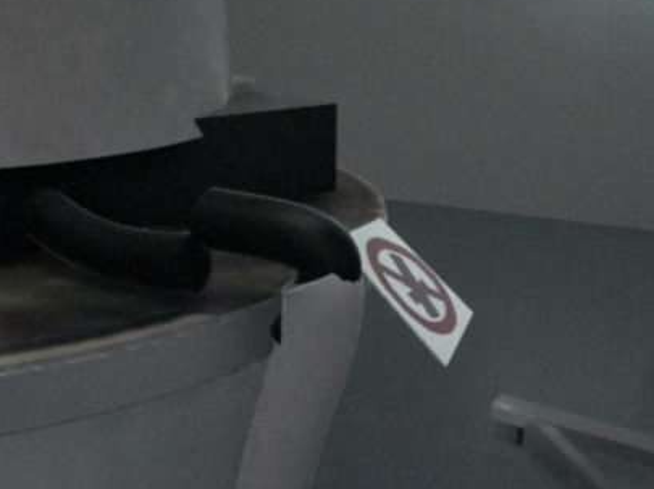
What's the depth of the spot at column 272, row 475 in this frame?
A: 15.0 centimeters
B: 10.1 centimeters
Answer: A
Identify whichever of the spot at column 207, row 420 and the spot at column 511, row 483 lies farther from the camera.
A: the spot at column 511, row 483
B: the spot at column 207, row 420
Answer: A
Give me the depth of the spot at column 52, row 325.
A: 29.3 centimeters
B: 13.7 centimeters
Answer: B
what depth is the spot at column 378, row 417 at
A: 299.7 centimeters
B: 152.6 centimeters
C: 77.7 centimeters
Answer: B
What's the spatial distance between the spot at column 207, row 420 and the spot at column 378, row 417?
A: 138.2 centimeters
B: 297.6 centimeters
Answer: A
